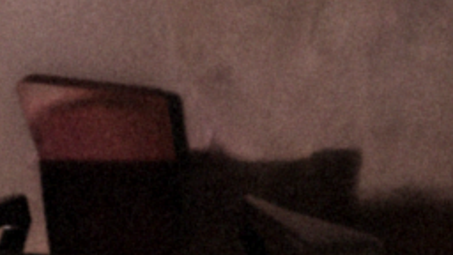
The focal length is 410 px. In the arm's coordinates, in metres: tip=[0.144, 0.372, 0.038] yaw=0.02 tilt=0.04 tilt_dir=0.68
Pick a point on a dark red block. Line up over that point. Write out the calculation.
Dark red block: pixel (115, 135)
Spot straight below the gripper: (132, 203)
Error right in the image ≈ -0.004 m
Error up in the image ≈ 0.029 m
Image right, in the arm's axes = (cos(yaw), sin(yaw)) = (cos(0.02), sin(0.02)) = (1.000, 0.020)
Image up, in the arm's axes = (-sin(yaw), cos(yaw)) = (-0.020, 1.000)
Move = error right · image right + error up · image up = -0.004 · (1.000, 0.020) + 0.029 · (-0.020, 1.000) = (-0.005, 0.029) m
Goal = tip + move = (0.144, 0.372) + (-0.005, 0.029) = (0.139, 0.401) m
Distance to move = √((-0.005)² + 0.029²) = 0.029 m
Lined up before the move (within 0.02 m)? 0.029 ≥ 0.02, so no
